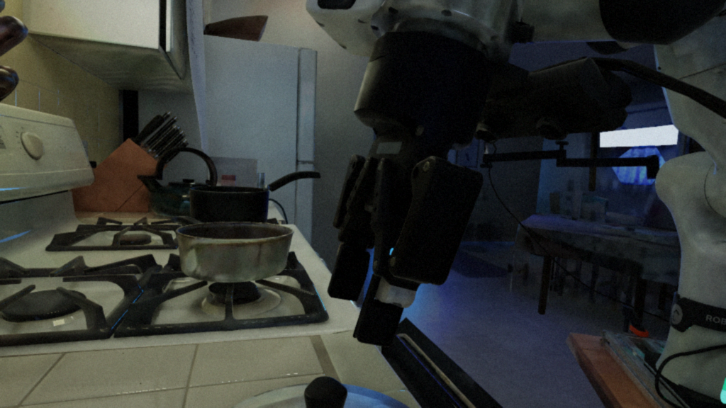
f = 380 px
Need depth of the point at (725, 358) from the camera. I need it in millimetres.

579 millimetres

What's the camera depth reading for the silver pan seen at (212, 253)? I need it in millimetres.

474 millimetres

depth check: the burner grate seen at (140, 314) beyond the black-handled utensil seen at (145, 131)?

no

